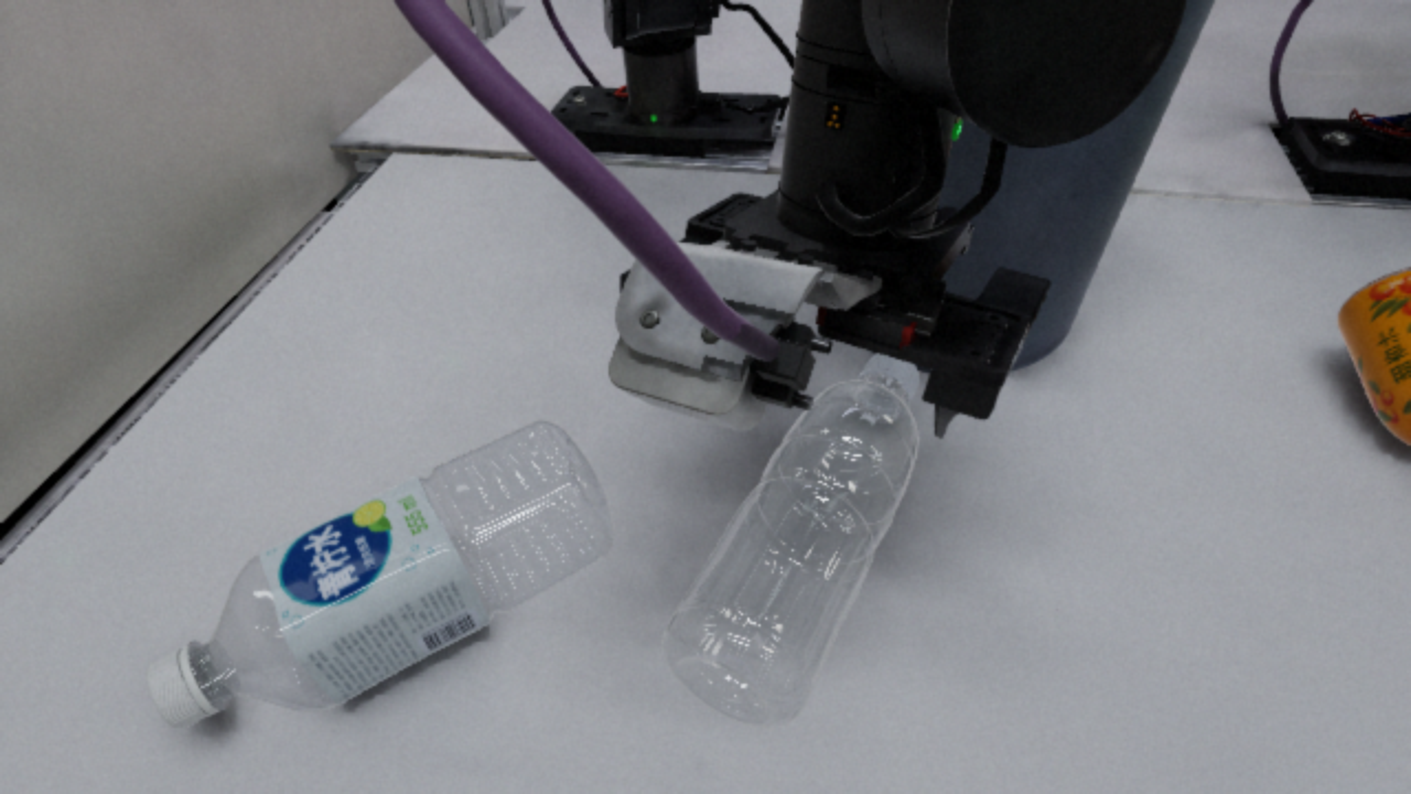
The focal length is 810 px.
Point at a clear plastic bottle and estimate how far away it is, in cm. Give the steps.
Position in the image: (369, 603)
Endpoints: (354, 506), (429, 654)
Apparent size = sqrt((429 - 354)**2 + (654 - 506)**2) = 166 px
Real size ~ 7.4 cm
Distance from the camera = focal length * real size / apparent size = 810 * 7.4 / 166 = 36.1 cm
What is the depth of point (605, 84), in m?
0.804
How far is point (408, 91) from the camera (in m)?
0.816
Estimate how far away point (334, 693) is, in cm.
34.3
